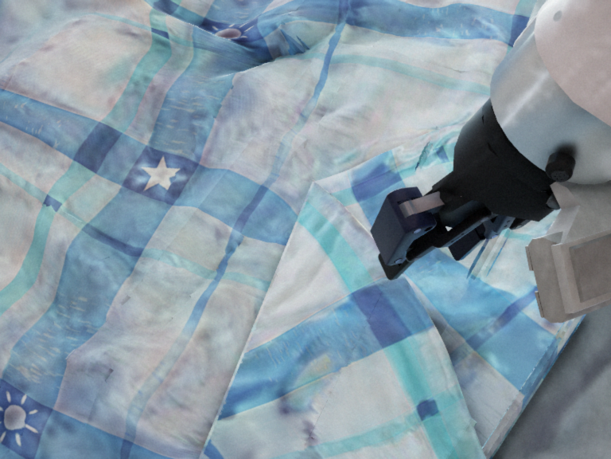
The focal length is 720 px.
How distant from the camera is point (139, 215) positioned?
0.738 metres

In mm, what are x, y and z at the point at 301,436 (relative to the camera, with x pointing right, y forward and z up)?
(-3, 552, -158)

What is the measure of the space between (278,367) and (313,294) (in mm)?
71

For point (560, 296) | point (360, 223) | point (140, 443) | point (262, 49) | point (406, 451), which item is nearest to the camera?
point (560, 296)

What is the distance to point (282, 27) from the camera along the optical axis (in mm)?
816

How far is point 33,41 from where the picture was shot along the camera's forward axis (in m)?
0.853

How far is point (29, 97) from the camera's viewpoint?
31.06 inches

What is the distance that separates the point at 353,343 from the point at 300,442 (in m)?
0.089

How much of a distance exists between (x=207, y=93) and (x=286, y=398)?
1.168ft

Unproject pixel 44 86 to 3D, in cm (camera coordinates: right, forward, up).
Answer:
(-28.7, 79.2, 15.7)

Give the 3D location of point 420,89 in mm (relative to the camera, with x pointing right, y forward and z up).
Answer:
(122, 764, 148)

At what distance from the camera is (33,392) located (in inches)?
24.76

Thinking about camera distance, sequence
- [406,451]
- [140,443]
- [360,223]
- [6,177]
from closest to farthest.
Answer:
[406,451] → [140,443] → [360,223] → [6,177]

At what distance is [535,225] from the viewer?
0.635 m

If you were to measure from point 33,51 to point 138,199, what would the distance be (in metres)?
0.231

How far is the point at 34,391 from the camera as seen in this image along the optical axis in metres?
0.628

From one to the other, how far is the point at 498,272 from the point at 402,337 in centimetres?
10.9

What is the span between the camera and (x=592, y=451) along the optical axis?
54.3 centimetres

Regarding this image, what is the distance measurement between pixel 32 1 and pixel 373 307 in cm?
61.8

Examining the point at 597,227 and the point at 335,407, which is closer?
the point at 597,227

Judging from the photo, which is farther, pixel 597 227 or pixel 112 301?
pixel 112 301

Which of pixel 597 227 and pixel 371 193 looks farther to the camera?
pixel 371 193

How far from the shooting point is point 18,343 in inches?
25.68
